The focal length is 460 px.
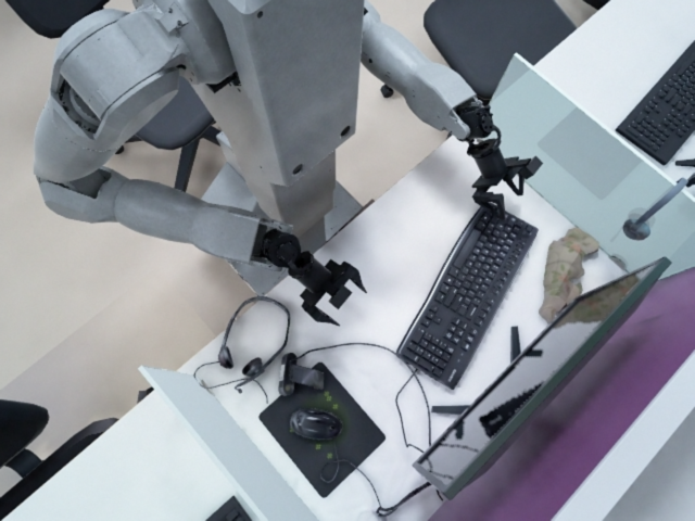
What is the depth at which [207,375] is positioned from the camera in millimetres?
1028

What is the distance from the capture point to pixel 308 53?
61.0 centimetres

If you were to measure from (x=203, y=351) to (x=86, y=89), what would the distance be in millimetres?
638

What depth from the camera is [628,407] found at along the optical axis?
2.244ft

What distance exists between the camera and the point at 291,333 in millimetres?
1058

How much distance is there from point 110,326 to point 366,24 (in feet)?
4.80

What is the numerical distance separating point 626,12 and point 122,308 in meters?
1.99

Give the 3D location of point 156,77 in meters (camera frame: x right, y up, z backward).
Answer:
(-0.233, 0.224, -0.563)

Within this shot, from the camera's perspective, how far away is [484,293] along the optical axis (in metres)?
1.07

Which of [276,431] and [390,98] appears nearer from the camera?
[276,431]

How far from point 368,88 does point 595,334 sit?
5.698 feet

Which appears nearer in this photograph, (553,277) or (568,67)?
(553,277)

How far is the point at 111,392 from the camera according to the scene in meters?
1.73

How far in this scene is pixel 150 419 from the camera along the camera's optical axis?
999 millimetres

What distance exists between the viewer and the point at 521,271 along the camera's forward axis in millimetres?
1111

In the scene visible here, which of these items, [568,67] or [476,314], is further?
[568,67]

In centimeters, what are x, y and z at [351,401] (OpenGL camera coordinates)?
(0.8, -31.0, -101.5)
